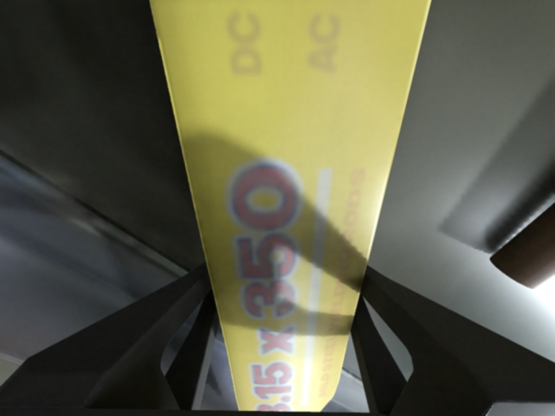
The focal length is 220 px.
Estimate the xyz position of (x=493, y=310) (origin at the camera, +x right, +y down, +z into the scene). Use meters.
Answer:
(0.159, 0.075, 0.159)

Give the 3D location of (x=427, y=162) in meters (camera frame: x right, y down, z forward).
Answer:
(0.072, -0.022, 0.103)

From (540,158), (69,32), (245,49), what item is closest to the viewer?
(245,49)

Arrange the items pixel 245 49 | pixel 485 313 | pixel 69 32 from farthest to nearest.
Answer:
pixel 485 313
pixel 69 32
pixel 245 49

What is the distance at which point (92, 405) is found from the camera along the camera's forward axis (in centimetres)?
3.6

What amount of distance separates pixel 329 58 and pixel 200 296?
0.08 metres

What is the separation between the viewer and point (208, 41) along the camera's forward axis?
4.5cm

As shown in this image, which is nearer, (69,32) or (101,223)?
(69,32)

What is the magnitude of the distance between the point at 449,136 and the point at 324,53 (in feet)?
0.27

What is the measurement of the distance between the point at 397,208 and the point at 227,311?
98mm

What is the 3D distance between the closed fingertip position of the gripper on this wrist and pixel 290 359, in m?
0.04

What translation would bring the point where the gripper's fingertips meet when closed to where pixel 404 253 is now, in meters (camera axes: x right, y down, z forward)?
(0.074, 0.000, 0.015)

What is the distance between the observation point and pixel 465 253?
5.16 inches

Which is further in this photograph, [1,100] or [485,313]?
[485,313]

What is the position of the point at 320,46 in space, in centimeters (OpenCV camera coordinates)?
(0.9, -3.5, 4.7)

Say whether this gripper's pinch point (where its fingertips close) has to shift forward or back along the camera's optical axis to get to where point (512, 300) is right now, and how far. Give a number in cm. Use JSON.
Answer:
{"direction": "forward", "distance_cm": 3.7}

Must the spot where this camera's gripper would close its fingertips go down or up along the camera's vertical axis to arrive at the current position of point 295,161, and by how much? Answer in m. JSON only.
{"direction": "up", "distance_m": 0.041}

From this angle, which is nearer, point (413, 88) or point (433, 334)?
point (433, 334)

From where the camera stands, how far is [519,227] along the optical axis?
4.77 inches

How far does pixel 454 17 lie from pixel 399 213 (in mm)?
81

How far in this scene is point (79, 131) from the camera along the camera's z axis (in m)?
0.10

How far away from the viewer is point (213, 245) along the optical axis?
0.07 m

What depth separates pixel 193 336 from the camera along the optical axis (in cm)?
8.9

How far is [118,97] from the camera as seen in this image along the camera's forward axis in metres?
0.09

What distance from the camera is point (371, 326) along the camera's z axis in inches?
3.59

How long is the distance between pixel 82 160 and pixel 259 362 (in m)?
0.13
